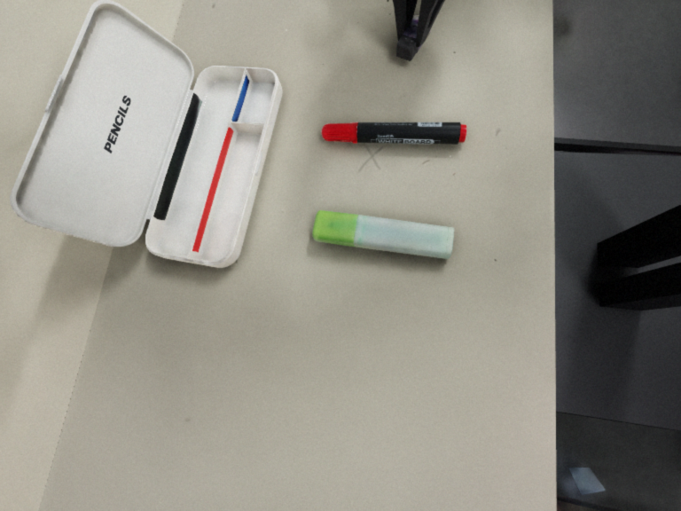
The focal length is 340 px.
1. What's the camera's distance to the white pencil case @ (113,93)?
295 millimetres
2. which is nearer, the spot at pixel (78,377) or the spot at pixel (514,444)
The spot at pixel (514,444)
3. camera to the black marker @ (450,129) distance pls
287 millimetres
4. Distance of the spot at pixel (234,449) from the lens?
269 millimetres
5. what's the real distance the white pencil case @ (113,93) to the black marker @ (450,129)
294 millimetres
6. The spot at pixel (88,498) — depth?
276 millimetres
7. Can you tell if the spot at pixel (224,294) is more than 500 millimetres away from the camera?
No
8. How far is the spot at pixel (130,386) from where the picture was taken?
294 millimetres
